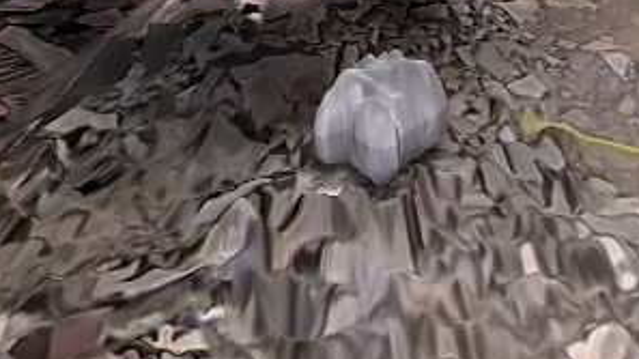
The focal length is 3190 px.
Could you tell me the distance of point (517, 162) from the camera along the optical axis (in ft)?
11.550

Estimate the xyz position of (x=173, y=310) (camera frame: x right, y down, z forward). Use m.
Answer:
(-0.150, 0.134, 3.281)

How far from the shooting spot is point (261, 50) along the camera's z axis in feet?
12.156

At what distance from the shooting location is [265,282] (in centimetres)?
331.6

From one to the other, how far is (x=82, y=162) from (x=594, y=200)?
571 mm

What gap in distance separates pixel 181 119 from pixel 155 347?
45.7 cm

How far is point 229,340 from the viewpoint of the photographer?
323.4 centimetres

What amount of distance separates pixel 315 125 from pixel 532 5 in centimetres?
45.7

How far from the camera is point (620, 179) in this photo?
350.5 cm

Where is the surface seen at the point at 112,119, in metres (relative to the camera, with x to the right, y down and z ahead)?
(-0.233, -0.068, 3.610)

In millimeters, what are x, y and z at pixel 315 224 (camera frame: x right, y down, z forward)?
(-5, 48, 3399)

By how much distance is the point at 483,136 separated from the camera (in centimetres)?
359.3

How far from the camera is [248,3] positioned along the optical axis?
381.0cm

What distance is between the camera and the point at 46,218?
3462 mm

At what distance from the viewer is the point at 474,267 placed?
3358 millimetres
